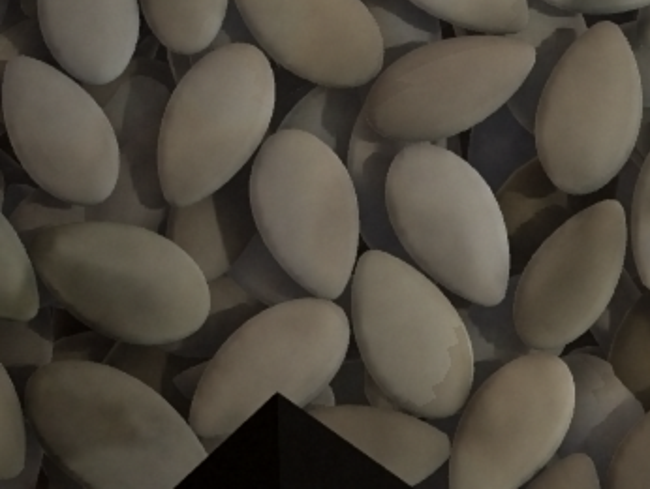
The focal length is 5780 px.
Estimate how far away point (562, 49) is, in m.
0.59
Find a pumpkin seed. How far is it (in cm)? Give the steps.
Position in the image: (607, 81)
Endpoints: (555, 183), (627, 40)
Size in the image = sqrt((627 - 555)^2 + (183 - 40)^2) = 160 px
True size: about 1.7 cm
Distance = focal length * true size / size in the image = 5780 * 1.7 / 160 = 61.4 cm
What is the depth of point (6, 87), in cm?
57.9
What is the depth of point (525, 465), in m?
0.56
